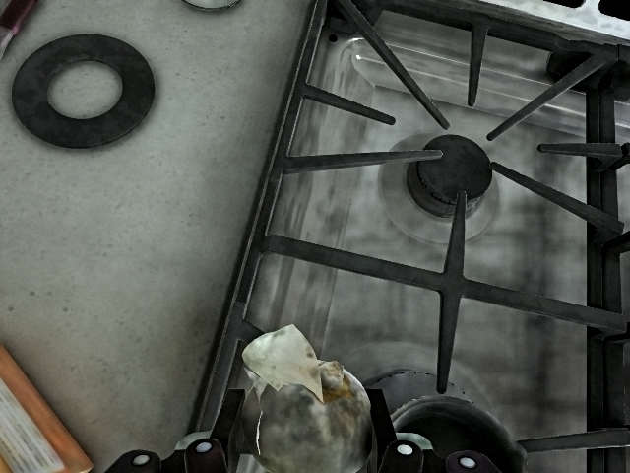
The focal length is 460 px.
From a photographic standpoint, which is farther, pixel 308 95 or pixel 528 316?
pixel 528 316

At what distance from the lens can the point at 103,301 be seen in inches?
13.34

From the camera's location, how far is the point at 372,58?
1.540ft

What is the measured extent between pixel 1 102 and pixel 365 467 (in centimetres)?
40.6

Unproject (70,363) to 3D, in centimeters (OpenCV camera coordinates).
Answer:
(-17.1, 8.9, 32.2)

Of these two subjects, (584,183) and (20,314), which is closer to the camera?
(20,314)

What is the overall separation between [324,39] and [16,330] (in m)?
0.352

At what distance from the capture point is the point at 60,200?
1.184 ft

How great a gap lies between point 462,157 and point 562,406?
22.3cm

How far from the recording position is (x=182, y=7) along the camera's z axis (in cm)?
43.8

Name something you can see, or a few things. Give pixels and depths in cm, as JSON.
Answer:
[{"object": "white garlic bulb", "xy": [303, 413], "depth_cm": 15.8}]

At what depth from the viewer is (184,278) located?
1.151ft

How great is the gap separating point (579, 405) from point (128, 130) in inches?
17.21

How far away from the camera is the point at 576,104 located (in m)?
0.469

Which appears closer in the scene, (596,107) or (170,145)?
(170,145)

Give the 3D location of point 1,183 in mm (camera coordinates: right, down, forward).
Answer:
(-246, -41, 360)

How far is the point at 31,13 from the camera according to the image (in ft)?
1.368

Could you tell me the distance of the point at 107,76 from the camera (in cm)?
40.4
